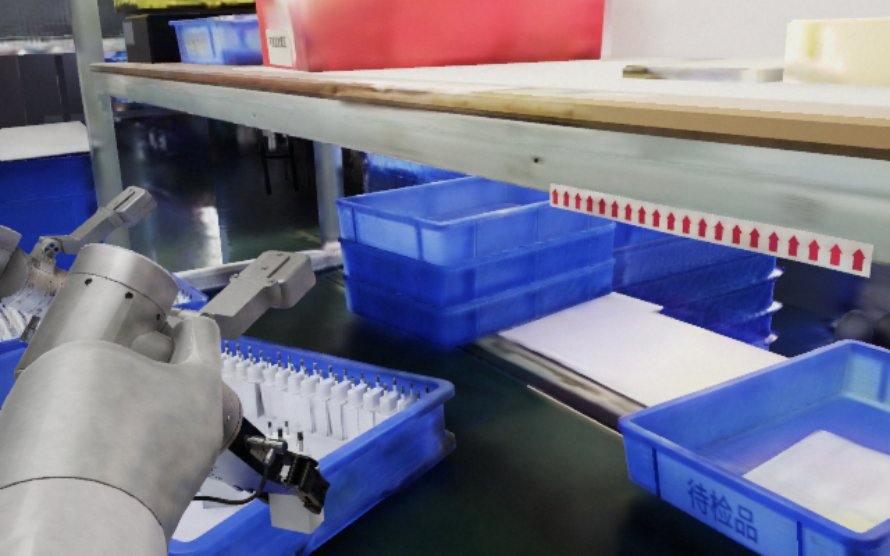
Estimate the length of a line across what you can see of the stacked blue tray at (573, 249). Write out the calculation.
True size ~ 48.5 cm
Opposite edges: (345, 274), (607, 260)
Apparent size = sqrt((607 - 345)**2 + (274 - 260)**2) = 262 px
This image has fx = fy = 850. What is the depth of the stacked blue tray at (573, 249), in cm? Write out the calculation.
Depth = focal length * true size / apparent size = 850 * 48.5 / 262 = 157.3 cm
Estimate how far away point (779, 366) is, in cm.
106.7
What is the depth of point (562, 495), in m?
0.943
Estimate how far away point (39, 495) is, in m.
0.293
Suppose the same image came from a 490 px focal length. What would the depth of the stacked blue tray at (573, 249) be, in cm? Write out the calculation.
Depth = focal length * true size / apparent size = 490 * 48.5 / 262 = 90.7 cm
